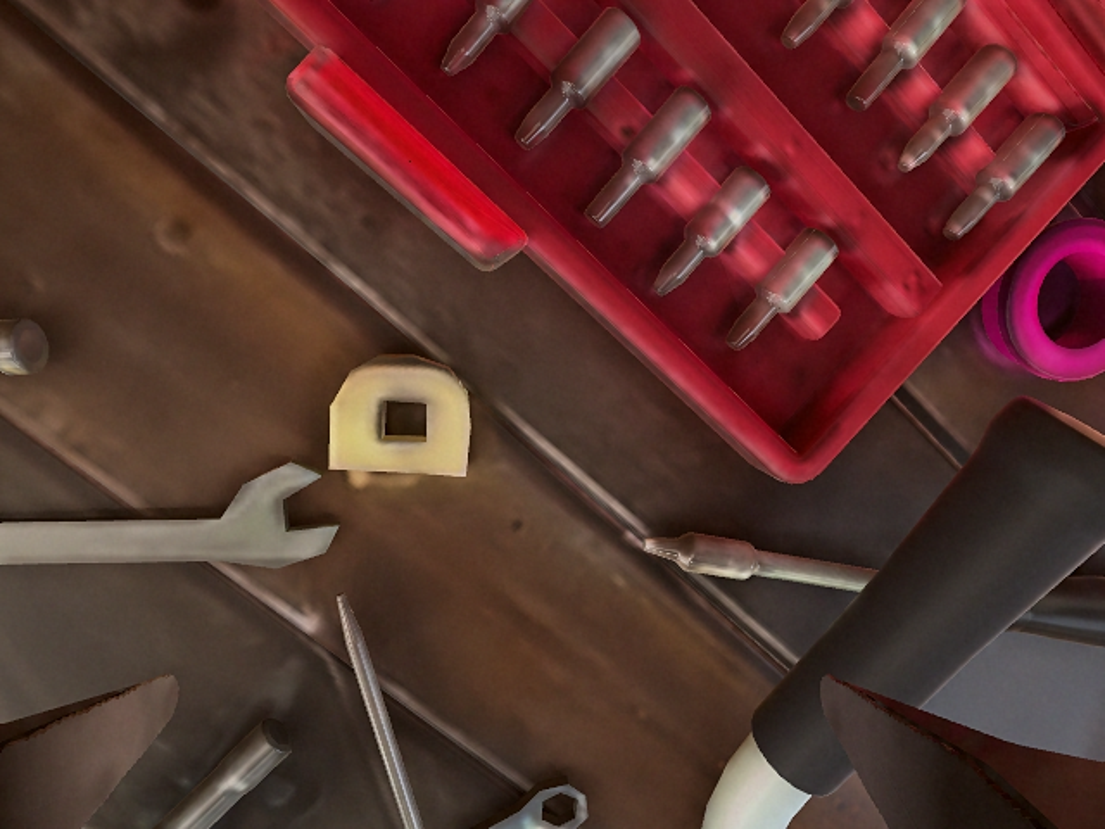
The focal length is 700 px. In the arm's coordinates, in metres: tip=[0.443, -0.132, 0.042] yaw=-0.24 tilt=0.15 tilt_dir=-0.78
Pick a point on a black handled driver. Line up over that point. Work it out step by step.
Black handled driver: at (705, 558)
Spot straight below the gripper: (482, 509)
Offset right in the image ≈ 0.058 m
Offset up in the image ≈ -0.013 m
Image right, in the arm's axes = (cos(yaw), sin(yaw)) = (cos(-0.24), sin(-0.24)) = (0.971, -0.238)
Image up, in the arm's axes = (-sin(yaw), cos(yaw)) = (0.238, 0.971)
Move = offset right × image right + offset up × image up = 0.058 × (0.971, -0.238) + (-0.013) × (0.238, 0.971) = (0.053, -0.026) m
New position = tip + move = (0.443, -0.132) + (0.053, -0.026) = (0.496, -0.158) m
Length of the move = √(0.053² + (-0.026)²) = 0.059 m
Lined up before the move (within 0.02 m)? 0.059 ≥ 0.02, so no
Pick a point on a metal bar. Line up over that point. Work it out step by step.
Metal bar: at (197, 807)
Spot straight below the gripper: (482, 509)
Offset right in the image ≈ -0.073 m
Offset up in the image ≈ -0.071 m
Image right, in the arm's axes = (cos(yaw), sin(yaw)) = (cos(-0.24), sin(-0.24)) = (0.971, -0.238)
Image up, in the arm's axes = (-sin(yaw), cos(yaw)) = (0.238, 0.971)
Move = offset right × image right + offset up × image up = -0.073 × (0.971, -0.238) + (-0.071) × (0.238, 0.971) = (-0.088, -0.052) m
New position = tip + move = (0.443, -0.132) + (-0.088, -0.052) = (0.355, -0.184) m
Length of the move = √((-0.088)² + (-0.052)²) = 0.102 m
Lined up before the move (within 0.02 m)? 0.102 ≥ 0.02, so no
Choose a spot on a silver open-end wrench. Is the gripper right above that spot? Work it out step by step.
Silver open-end wrench: at (173, 539)
Spot straight below the gripper: (482, 509)
Offset right in the image ≈ -0.076 m
Offset up in the image ≈ -0.003 m
Image right, in the arm's axes = (cos(yaw), sin(yaw)) = (cos(-0.24), sin(-0.24)) = (0.971, -0.238)
Image up, in the arm's axes = (-sin(yaw), cos(yaw)) = (0.238, 0.971)
Move = offset right × image right + offset up × image up = -0.076 × (0.971, -0.238) + (-0.003) × (0.238, 0.971) = (-0.075, 0.015) m
New position = tip + move = (0.443, -0.132) + (-0.075, 0.015) = (0.368, -0.117) m
Length of the move = √((-0.075)² + 0.015²) = 0.076 m
Lined up (within 0.02 m)? 0.076 ≥ 0.02, so no
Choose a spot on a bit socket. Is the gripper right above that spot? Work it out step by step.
Bit socket: at (962, 102)
Spot straight below the gripper: (482, 509)
Offset right in the image ≈ 0.115 m
Offset up in the image ≈ 0.101 m
Image right, in the arm's axes = (cos(yaw), sin(yaw)) = (cos(-0.24), sin(-0.24)) = (0.971, -0.238)
Image up, in the arm's axes = (-sin(yaw), cos(yaw)) = (0.238, 0.971)
Move = offset right × image right + offset up × image up = 0.115 × (0.971, -0.238) + 0.101 × (0.238, 0.971) = (0.136, 0.071) m
New position = tip + move = (0.443, -0.132) + (0.136, 0.071) = (0.579, -0.061) m
Length of the move = √(0.136² + 0.071²) = 0.153 m
Lined up (within 0.02 m)? 0.153 ≥ 0.02, so no
